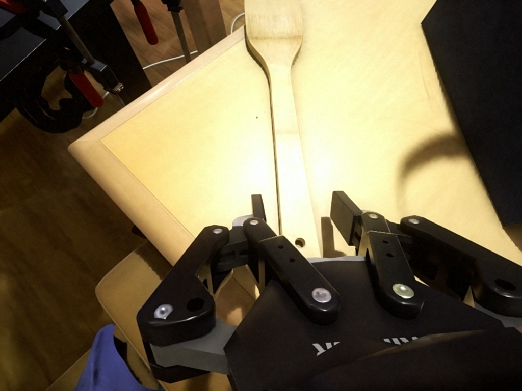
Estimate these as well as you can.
**Question:** What is the depth gap between the gripper fingertips and the wooden spatula at pixel [264, 39], along the approach direction only (mm)?
**Answer:** Projected onto the approach axis, the distance from the fingertips to the wooden spatula at pixel [264, 39] comes to 131 millimetres.

**Question:** For the next grasp on the wooden spatula at pixel [264, 39], shift left or shift right?
**Answer:** With the gripper as reference, the wooden spatula at pixel [264, 39] sits to the left.

**Question:** what in-plane offset gets the end effector aligned with the point at [170, 170] in the wrist cam view
Give it in mm.
**Answer:** Centering the claw on the point at [170, 170] means moving it 98 millimetres to the left and 14 millimetres up.

**Question:** Tell me how much farther the gripper must advance to line up with the point at [52, 45]. Give it in mm.
**Answer:** Only counting the approach direction, the point at [52, 45] is forward of the fingertip plane by 223 millimetres.

**Question:** Tell me whether the point at [473, 161] sits left of the fingers.
**Answer:** no

**Question:** Tell me whether the jaws would still fall short of the point at [170, 170] once pushed 30 millimetres along their axis.
**Answer:** yes

**Question:** wrist cam says up or down from the gripper's centerline for the point at [52, 45]?
**Answer:** The gripper, to aim squarely at the point at [52, 45], must move in the image up.

